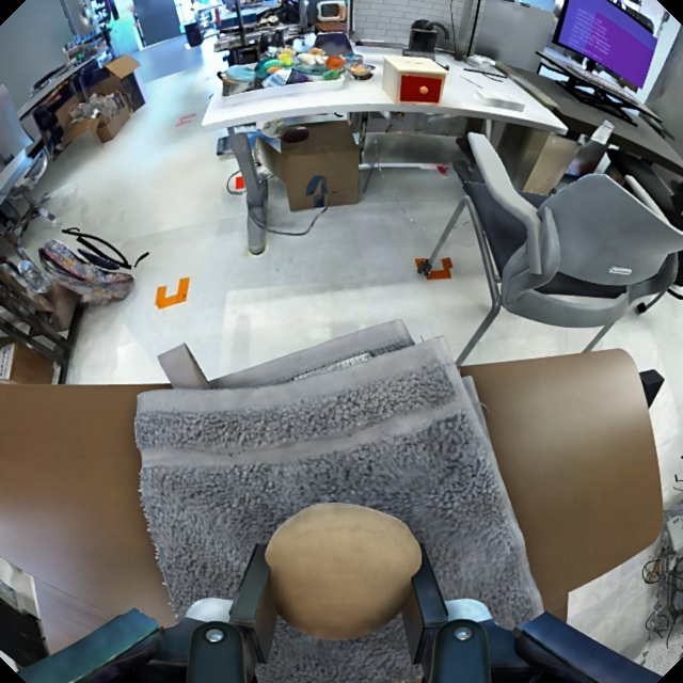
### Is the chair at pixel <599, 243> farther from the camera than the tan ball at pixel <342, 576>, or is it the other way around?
The chair is farther.

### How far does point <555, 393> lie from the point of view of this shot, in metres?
It's 0.16 m away.

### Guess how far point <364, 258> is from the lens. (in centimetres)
About 124 cm.

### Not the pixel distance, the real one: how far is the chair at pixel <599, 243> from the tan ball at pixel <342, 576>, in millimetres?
roughly 652 mm

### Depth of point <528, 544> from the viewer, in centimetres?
Maybe 13 cm.

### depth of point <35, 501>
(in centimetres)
I'd say 13 cm.

